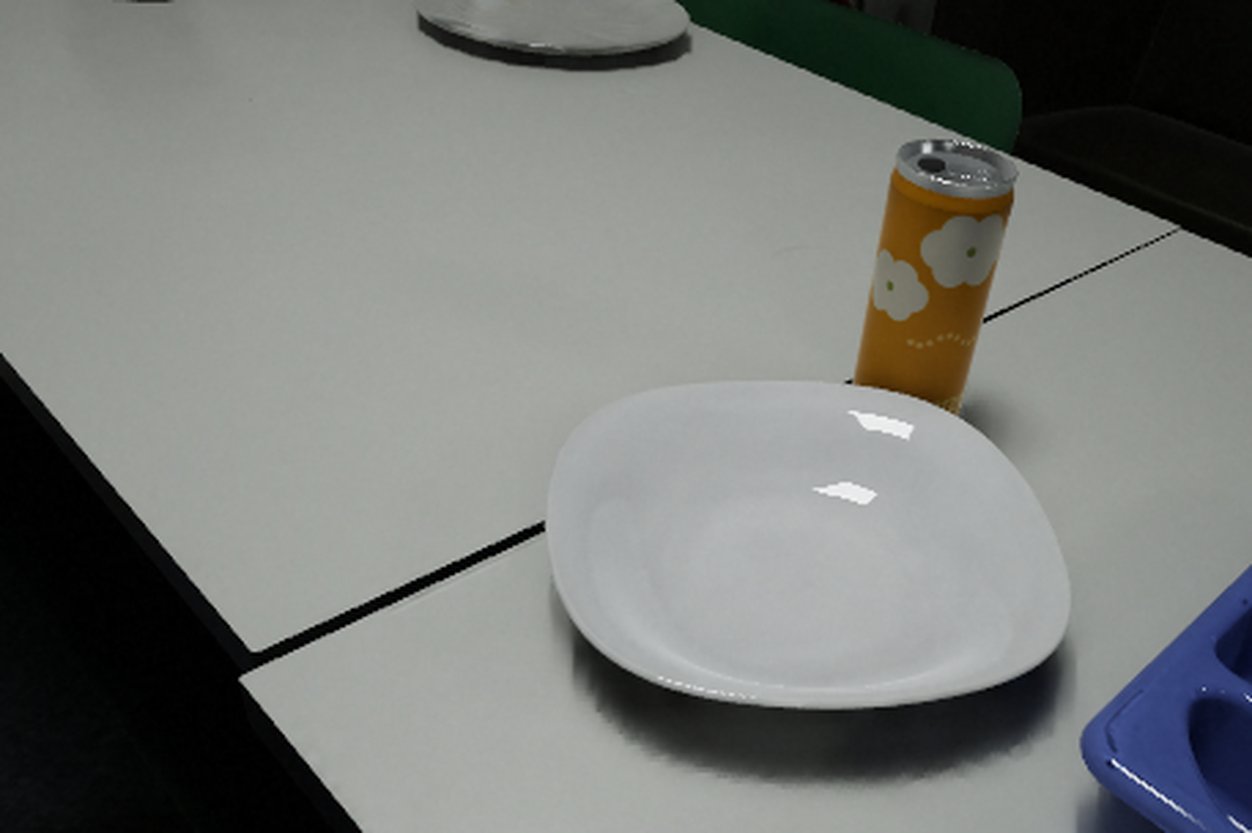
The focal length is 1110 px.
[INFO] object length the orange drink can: 12.2 cm.
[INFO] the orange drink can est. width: 5.5 cm.
